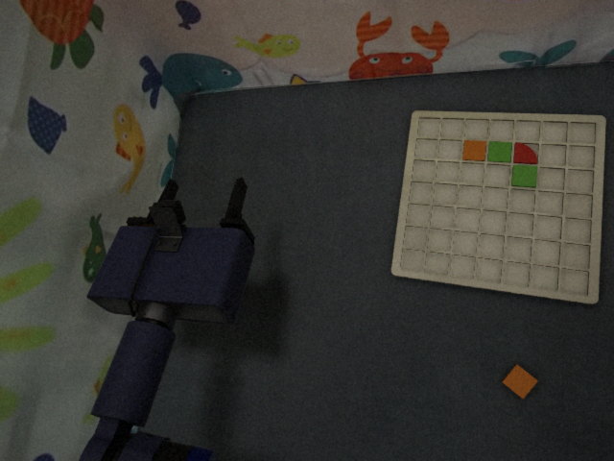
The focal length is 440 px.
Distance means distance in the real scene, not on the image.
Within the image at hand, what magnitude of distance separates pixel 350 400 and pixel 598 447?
263mm

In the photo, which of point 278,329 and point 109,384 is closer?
point 109,384

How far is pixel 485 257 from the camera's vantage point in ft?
1.71

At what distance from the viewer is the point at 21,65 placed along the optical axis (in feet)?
1.30

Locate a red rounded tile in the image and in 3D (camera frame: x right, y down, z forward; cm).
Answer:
(521, 151), at (26.3, -9.7, 53.4)

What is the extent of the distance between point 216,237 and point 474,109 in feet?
1.24

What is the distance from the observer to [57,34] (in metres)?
0.43

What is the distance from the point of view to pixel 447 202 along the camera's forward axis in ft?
1.81

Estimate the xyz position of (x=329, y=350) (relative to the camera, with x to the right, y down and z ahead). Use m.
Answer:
(0.029, 0.153, 0.559)

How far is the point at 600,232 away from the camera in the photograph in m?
0.49

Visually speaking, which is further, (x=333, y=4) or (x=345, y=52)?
(x=345, y=52)

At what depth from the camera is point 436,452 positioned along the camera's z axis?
497 mm

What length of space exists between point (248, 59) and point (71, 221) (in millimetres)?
324

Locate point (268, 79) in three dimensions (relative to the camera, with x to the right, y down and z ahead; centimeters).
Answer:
(-5.9, -23.0, 66.3)

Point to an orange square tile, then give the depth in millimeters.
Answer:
(513, 379), 485 millimeters

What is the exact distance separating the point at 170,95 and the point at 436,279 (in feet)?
1.56

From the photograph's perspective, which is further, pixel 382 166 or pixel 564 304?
pixel 382 166

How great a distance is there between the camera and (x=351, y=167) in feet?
1.99

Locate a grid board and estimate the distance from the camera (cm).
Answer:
(563, 218), 50.5 cm

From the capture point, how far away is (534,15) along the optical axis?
0.48m
